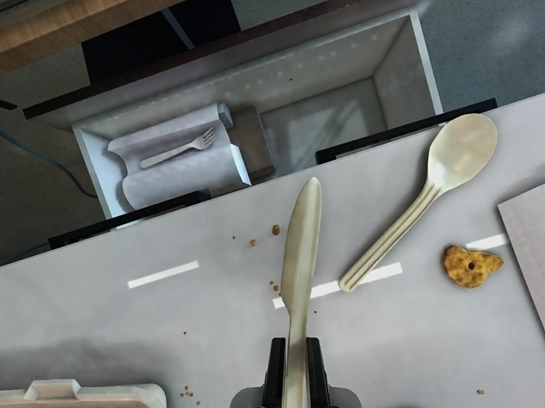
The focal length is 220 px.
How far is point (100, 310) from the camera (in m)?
0.17
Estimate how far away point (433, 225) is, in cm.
15.3
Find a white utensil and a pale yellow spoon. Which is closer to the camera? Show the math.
White utensil: pixel (199, 146), depth ≈ 45.6 cm
Pale yellow spoon: pixel (452, 146), depth ≈ 14.7 cm
Depths: 14.7 < 45.6
Answer: pale yellow spoon
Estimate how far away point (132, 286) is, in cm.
16.3
